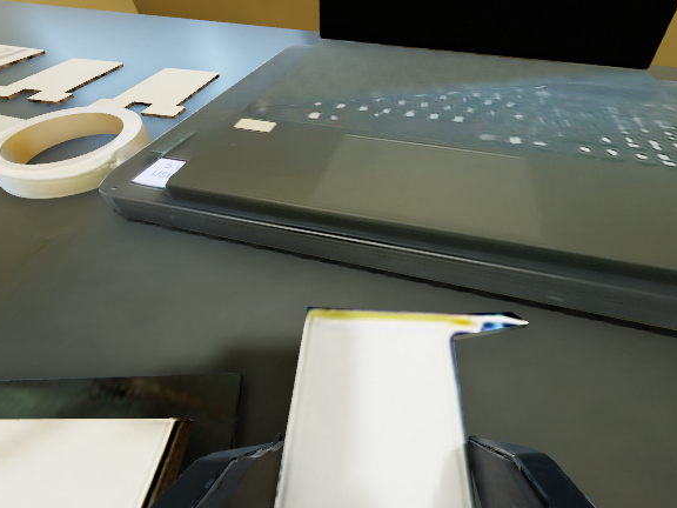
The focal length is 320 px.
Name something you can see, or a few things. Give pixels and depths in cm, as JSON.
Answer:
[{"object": "laptop computer", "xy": [483, 147], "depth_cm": 19.6}, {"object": "cream masking tape roll", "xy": [66, 179], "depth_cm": 23.1}, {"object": "white strip", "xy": [352, 422], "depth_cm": 8.1}]

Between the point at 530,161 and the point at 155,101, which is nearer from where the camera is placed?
the point at 530,161

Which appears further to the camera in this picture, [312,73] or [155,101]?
[155,101]

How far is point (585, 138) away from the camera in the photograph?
0.20m

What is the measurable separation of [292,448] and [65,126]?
32.4 cm

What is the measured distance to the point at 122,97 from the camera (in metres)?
0.34

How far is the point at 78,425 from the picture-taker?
0.12 m

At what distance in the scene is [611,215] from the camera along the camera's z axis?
0.485ft

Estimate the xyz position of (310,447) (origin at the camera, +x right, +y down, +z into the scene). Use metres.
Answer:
(-0.006, 0.047, 0.079)

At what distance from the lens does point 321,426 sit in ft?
0.27

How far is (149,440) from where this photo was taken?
118mm

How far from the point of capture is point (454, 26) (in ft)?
0.98

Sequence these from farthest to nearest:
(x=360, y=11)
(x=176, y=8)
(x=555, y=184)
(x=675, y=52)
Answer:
1. (x=176, y=8)
2. (x=675, y=52)
3. (x=360, y=11)
4. (x=555, y=184)

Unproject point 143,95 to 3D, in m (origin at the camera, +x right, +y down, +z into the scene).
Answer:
(-0.185, -0.154, 0.337)

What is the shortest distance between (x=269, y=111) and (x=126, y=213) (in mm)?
116

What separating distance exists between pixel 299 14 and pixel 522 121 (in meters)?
1.05

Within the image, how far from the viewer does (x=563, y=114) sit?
218 millimetres

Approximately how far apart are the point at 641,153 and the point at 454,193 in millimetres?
136
